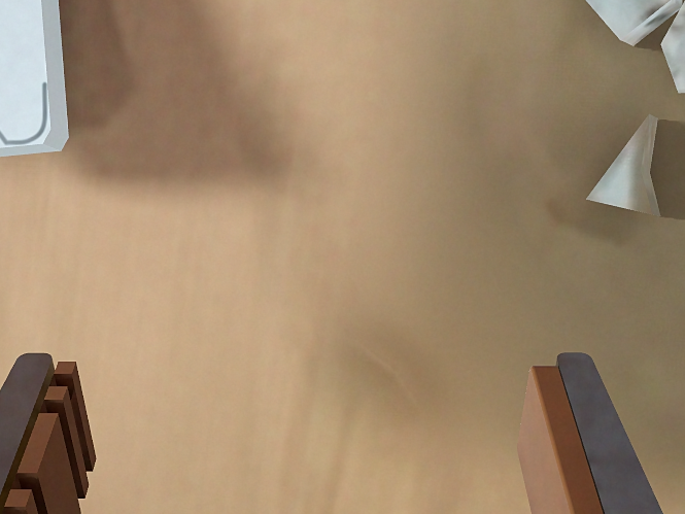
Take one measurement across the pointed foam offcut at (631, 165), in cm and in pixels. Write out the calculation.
Actual size ≈ 2.0 cm
Edge pixels: (622, 207), (642, 123)
Size in the image = √((642 − 622)² + (207 − 123)²) = 86 px
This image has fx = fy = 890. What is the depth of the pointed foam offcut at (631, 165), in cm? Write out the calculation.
Distance = focal length × actual size / size in the image = 890 × 2.0 / 86 = 20.7 cm
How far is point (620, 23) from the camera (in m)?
0.20
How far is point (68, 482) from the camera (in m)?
0.10
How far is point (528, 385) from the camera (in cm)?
10.3
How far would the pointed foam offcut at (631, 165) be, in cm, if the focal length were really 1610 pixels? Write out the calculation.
Distance = focal length × actual size / size in the image = 1610 × 2.0 / 86 = 37.4 cm
